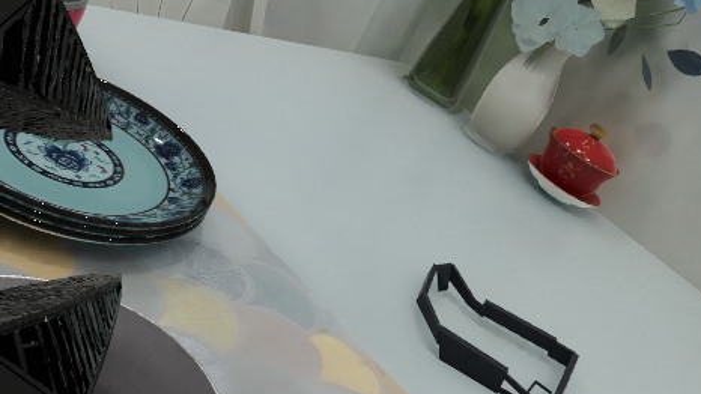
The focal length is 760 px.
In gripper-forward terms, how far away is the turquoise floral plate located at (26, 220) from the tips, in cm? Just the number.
17.7
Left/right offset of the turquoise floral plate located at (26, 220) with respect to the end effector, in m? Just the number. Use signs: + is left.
0.128
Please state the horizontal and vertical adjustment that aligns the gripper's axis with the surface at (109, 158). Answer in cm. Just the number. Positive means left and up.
[13.2, 3.0]
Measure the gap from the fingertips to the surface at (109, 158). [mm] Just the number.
310
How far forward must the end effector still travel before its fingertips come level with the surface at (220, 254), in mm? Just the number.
288
